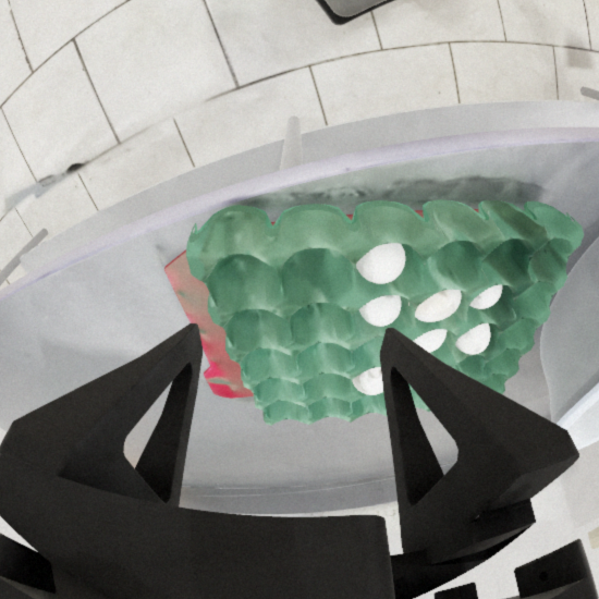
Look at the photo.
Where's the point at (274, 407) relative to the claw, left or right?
Left.
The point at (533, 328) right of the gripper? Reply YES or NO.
YES.
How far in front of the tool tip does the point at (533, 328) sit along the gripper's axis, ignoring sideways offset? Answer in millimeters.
About 123 millimeters.
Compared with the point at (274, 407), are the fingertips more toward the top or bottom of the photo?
Top.
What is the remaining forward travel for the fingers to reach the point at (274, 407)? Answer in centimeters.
About 14.8 centimeters.
